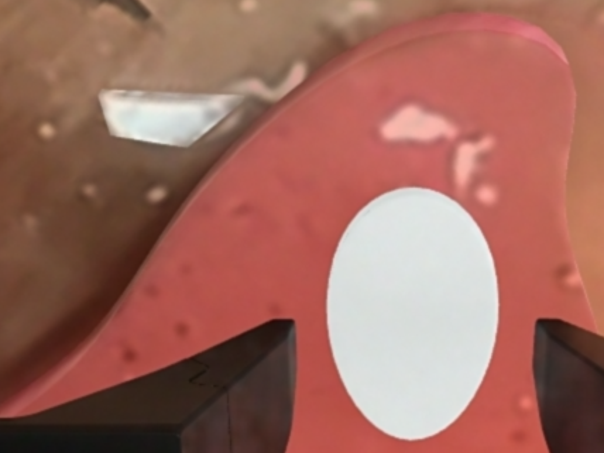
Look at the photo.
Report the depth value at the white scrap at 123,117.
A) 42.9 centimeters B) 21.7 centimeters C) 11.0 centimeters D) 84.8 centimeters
B)
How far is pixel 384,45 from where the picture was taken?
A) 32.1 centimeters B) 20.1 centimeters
B)
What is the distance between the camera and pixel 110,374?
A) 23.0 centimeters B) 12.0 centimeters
A)
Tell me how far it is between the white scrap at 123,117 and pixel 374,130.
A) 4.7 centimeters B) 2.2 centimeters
A)
